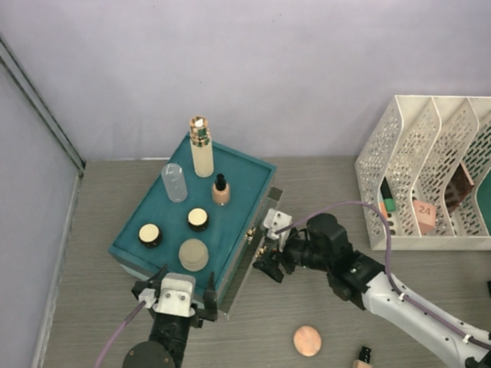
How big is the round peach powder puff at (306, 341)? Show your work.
Real span ≈ 6.0 cm
Endpoints: (294, 341), (321, 341)
Span in pixels = 321 − 294 = 27 px
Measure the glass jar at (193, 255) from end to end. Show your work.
Real span ≈ 5.9 cm
Endpoints: (188, 239), (198, 269)
Span in pixels = √((198 − 188)² + (269 − 239)²) = 32 px
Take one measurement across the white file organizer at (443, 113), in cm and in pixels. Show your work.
Real span ≈ 36.5 cm
Endpoints: (422, 96), (422, 249)
Span in pixels = 249 − 96 = 153 px
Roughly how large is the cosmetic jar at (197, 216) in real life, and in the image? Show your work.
Real span ≈ 4.9 cm
Endpoints: (197, 207), (197, 232)
Span in pixels = 232 − 207 = 25 px
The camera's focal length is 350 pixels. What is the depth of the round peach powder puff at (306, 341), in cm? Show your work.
Depth = focal length × real span / span in pixels = 350 × 6.0 / 27 = 77.8 cm
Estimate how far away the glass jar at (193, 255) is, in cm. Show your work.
Depth = focal length × real span / span in pixels = 350 × 5.9 / 32 = 64.5 cm
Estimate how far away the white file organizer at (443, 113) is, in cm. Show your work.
Depth = focal length × real span / span in pixels = 350 × 36.5 / 153 = 83.5 cm
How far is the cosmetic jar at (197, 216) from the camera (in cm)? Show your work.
Depth = focal length × real span / span in pixels = 350 × 4.9 / 25 = 68.6 cm
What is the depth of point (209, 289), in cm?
55.8
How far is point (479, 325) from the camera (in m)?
0.79
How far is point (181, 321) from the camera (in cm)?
51.4
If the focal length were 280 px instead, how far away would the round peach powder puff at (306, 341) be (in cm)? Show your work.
Depth = focal length × real span / span in pixels = 280 × 6.0 / 27 = 62.2 cm
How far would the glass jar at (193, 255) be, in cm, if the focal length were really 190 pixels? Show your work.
Depth = focal length × real span / span in pixels = 190 × 5.9 / 32 = 35.0 cm
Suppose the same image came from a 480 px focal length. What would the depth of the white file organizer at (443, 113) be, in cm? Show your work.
Depth = focal length × real span / span in pixels = 480 × 36.5 / 153 = 114.5 cm
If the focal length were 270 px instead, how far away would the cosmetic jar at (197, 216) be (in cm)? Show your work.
Depth = focal length × real span / span in pixels = 270 × 4.9 / 25 = 52.9 cm
